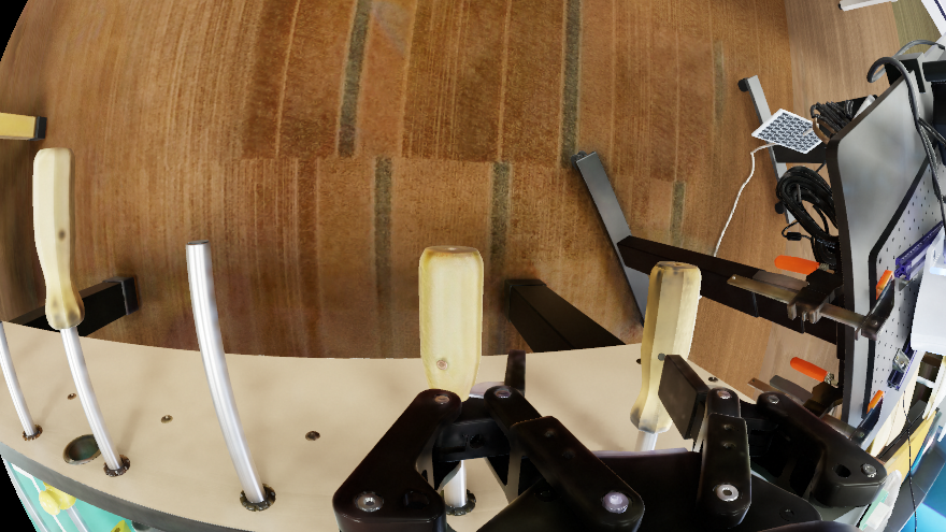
Input: Along the direction of approach, how far does the clamp @ (820, 292) lie ahead of the tips (mm)? Reply in plain English.
Output: The clamp @ (820, 292) is 203 mm ahead.
Input: How far is the spot at pixel (466, 499) from where the fingertips are (mm)? Reply in plain English.
Output: The fingertips are 152 mm from the spot at pixel (466, 499).
Input: Compared with the jaws, is the clamp @ (820, 292) on the left or the right? Reply in plain English.
Output: Right, judging by the image.
Input: Closer to the jaws, the spot at pixel (366, 432) or is it the spot at pixel (688, 274)? Reply in plain English.
Output: the spot at pixel (688, 274)
